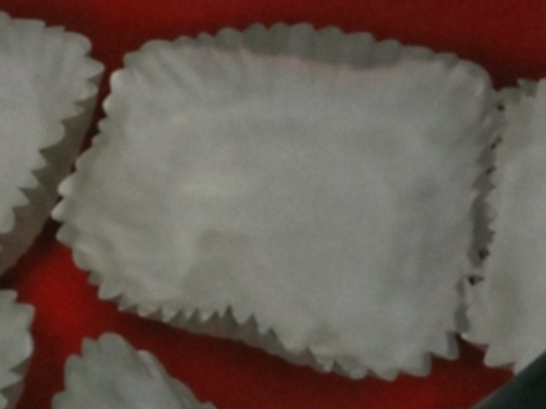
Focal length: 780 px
Calculate the distance from the paper cup at column 306, row 163 to pixel column 327, row 123. -> That's roughly 1.0 cm.
What is the distance between the camera and the paper cup at column 306, row 163? -> Maybe 18.3 cm.
the depth at pixel column 482, row 247? -> 14.6 cm from the camera.
Pixel column 461, row 239 from pixel column 264, row 295, distance? -> About 4.2 cm.
Tell me the distance between pixel column 155, row 161 and pixel column 356, row 335. -> Straight line: 6.0 cm.
